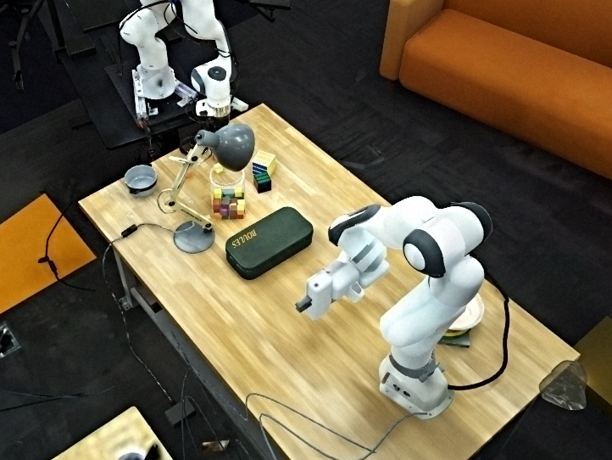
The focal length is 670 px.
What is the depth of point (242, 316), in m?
2.202
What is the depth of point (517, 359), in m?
2.060
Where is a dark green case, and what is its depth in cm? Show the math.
Pixel: (250, 248)
Edges: (230, 265), (306, 219)
Span in the image = √((306 − 230)² + (265 − 219)²) = 89 px
Actual span ≈ 31.5 cm
Depth = focal length × actual span / span in the image = 670 × 31.5 / 89 = 237.1 cm
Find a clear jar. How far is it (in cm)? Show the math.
Pixel: (231, 203)
Edges: (210, 192), (244, 190)
Span in the image = √((244 − 210)² + (192 − 190)²) = 34 px
Actual span ≈ 12.2 cm
Depth = focal length × actual span / span in the image = 670 × 12.2 / 34 = 240.4 cm
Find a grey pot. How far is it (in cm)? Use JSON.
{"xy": [147, 179], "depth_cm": 263.4}
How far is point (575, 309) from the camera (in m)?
3.019
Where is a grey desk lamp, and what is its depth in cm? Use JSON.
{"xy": [239, 147], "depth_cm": 206.8}
